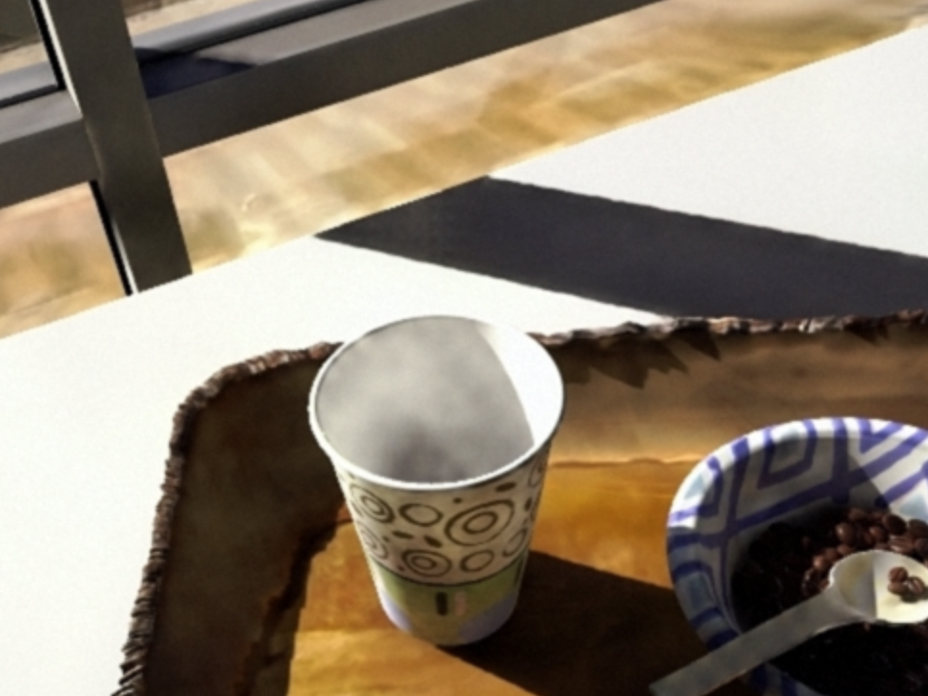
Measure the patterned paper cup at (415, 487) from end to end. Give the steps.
Real size ≈ 12.4 cm
Edges: (384, 611), (460, 311)
Size in the image = sqrt((460 - 384)^2 + (611 - 311)^2) = 309 px
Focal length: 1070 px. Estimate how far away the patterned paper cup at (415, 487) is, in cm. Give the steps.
Distance = focal length * real size / size in the image = 1070 * 12.4 / 309 = 42.9 cm
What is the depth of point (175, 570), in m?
0.43
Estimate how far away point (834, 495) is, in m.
0.45
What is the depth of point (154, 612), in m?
0.41
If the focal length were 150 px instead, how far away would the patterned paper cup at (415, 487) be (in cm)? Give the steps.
Distance = focal length * real size / size in the image = 150 * 12.4 / 309 = 6.0 cm
